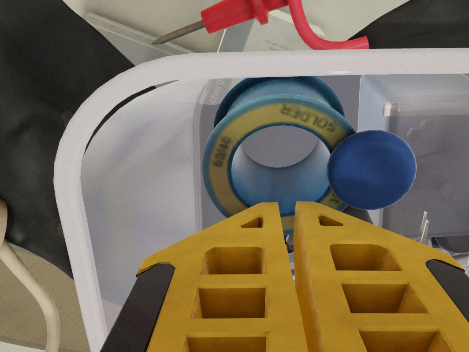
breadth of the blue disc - 20 mm
